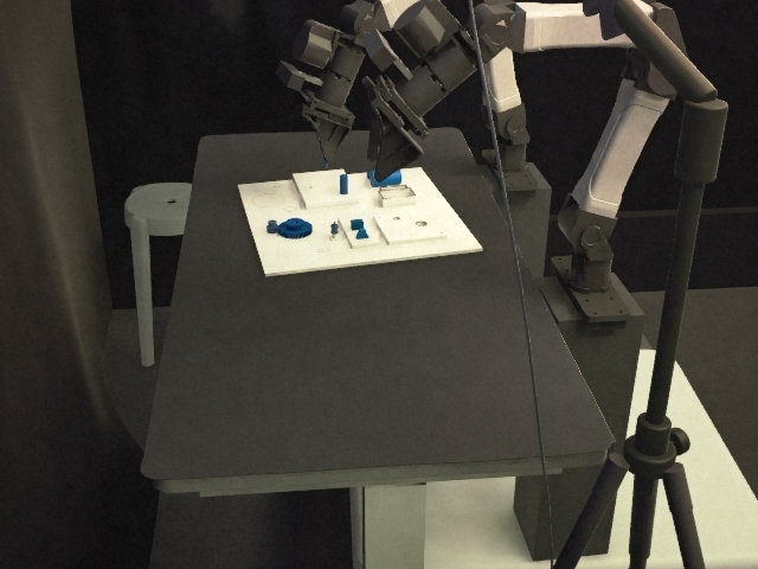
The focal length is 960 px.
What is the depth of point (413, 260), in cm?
166.1
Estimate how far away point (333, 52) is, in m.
1.687
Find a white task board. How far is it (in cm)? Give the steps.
Pixel: (409, 204)
Edges: (250, 228), (449, 205)
Apparent span = √((449 - 250)² + (228 - 205)²) = 200 px
Real span ≈ 38.4 cm
Distance from the camera = focal length · real span / apparent span = 960 · 38.4 / 200 = 184.3 cm
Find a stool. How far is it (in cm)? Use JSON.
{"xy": [154, 211], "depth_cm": 272.6}
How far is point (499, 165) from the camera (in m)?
1.020
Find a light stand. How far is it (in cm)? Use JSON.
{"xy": [643, 447], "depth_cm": 103.0}
